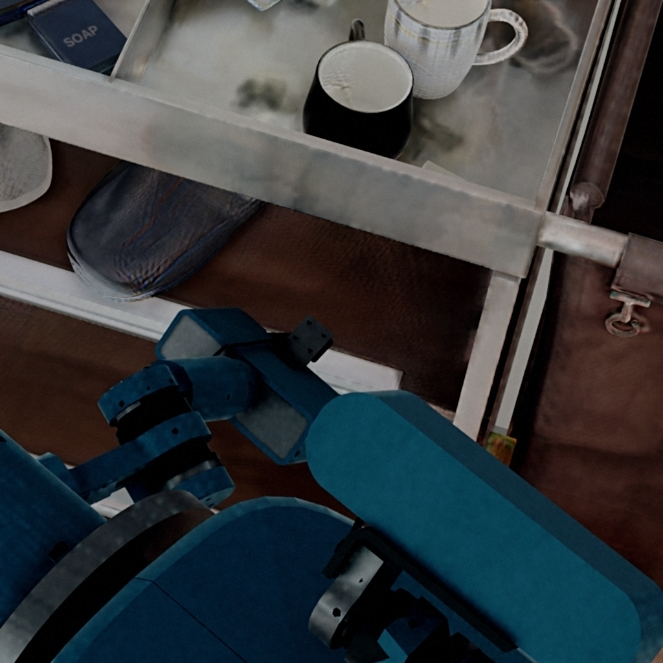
How far away does point <42, 650> sit from the point where this was shot? Use a full sentence.

The camera depth at point <42, 650> is 1.14 metres.

How far away does point <220, 87> sit from the point where this was shot? Use a full sentence.

The camera depth at point <220, 87> is 1.96 metres.

How far away does point <662, 208> sit from the point where this was shot? Use a full sentence.

The camera depth at point <662, 208> is 2.40 metres.

How far away does point <572, 198> sit from the point where this was shot? Use a full sentence.

The camera depth at point <572, 198> is 1.89 metres.

How far away does point <272, 403> sit from the point where this was shot? Use a full sentence.

The camera depth at point <272, 403> is 1.86 metres.

How far away does point <384, 387> sit from the point where this was shot? Use a full sentence.

The camera depth at point <384, 387> is 2.09 metres.

What's the depth to point <392, 388>? Use a full sentence.

The picture puts point <392, 388> at a depth of 2.09 metres.

Please determine how far apart point <384, 387> and point <272, 403> are. Use a full sentence.

As the crow flies, point <384, 387> to point <272, 403> is 0.25 metres.

